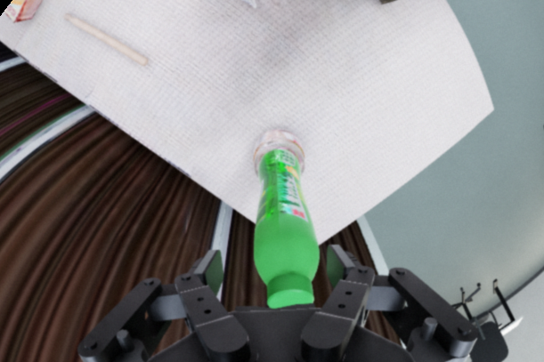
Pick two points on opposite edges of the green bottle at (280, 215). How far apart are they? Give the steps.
Real span ≈ 5.6 cm
Endpoints: (256, 218), (309, 213)
Span in pixels = √((309 − 256)² + (218 − 213)²) = 53 px
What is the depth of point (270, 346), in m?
0.065
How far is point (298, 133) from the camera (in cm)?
40.6
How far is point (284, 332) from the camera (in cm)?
7.1
